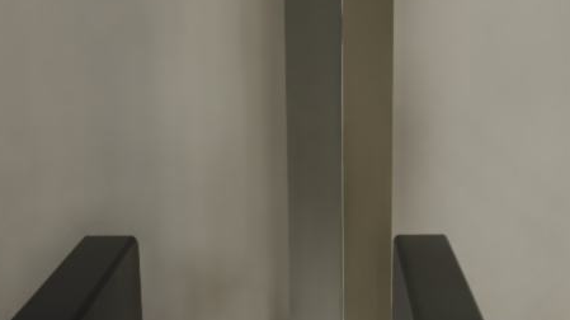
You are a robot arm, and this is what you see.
Query: For this photo, is the spot at (460, 45) or the spot at (386, 8) closer to the camera?
Result: spot at (386, 8)
Query: Report the depth value at the spot at (127, 310). Answer in centimetres. Just the number.
Result: 12.0
Query: How far from the camera would you say the spot at (552, 172) is, in centimetres? Just the number.
Result: 24.5
Query: I want to know how far the spot at (178, 65) is from the spot at (83, 53). Answer in centimetres. Just the number.
Result: 1.8
Query: Judge whether the spot at (83, 53) lies more than 6 cm away from the camera.
Result: Yes
